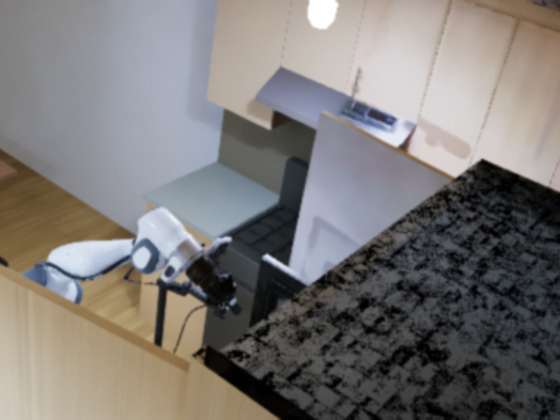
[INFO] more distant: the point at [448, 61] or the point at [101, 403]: The point at [448, 61]
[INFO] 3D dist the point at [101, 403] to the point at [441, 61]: 2.33m
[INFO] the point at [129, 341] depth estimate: 0.95m
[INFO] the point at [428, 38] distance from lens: 2.98m
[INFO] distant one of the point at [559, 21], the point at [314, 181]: The point at [559, 21]
